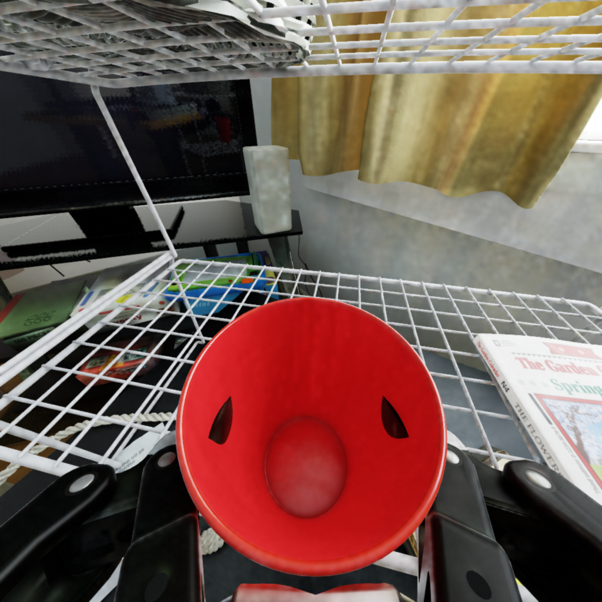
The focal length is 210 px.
**Question:** how to center the jaws on the white wire shelf located at (41,59)? left or right, up or down, how much
Give it in inches. Positive means right and down.
**Answer:** [-7.5, -8.3]

**Question:** Ignoring left-right and up-down, how far ahead of the fingers along the tool axis is the white wire shelf located at (41,59)? Give it in inches.
**Answer:** 3.1

